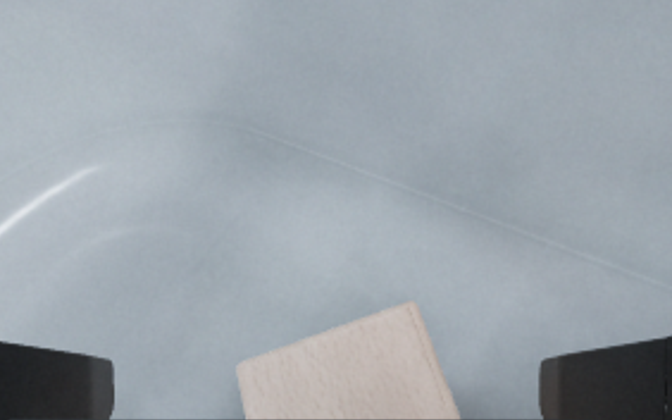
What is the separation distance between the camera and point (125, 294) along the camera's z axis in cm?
26.4

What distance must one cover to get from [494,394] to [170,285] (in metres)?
0.110

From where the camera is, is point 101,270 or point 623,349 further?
point 101,270

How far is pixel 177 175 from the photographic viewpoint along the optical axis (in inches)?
11.17

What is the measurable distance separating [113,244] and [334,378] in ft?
0.422

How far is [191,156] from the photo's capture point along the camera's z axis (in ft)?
0.924

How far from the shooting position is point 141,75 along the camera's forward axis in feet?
0.882

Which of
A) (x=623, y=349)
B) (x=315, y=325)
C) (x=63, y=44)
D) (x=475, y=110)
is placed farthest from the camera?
(x=63, y=44)

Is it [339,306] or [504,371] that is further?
[339,306]

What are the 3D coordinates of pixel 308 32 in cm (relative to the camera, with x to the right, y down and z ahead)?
(-0.8, -5.1, 22.5)

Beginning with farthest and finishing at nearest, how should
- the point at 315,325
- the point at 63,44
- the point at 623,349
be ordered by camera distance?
the point at 63,44 → the point at 315,325 → the point at 623,349

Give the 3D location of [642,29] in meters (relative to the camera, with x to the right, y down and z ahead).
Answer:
(0.064, -0.038, 0.166)

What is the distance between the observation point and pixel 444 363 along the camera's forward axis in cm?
22.4

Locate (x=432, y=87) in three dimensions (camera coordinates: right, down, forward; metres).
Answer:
(0.026, -0.032, 0.209)

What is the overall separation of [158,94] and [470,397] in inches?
5.67

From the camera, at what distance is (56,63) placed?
0.875 feet

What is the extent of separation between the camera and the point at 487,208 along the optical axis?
0.223 m

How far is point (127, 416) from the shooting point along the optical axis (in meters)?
0.239

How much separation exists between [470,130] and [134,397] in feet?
0.418

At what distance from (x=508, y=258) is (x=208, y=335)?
9.4 centimetres

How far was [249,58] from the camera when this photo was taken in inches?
9.72

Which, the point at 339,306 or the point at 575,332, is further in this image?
the point at 339,306

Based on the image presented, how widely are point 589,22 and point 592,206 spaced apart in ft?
0.163
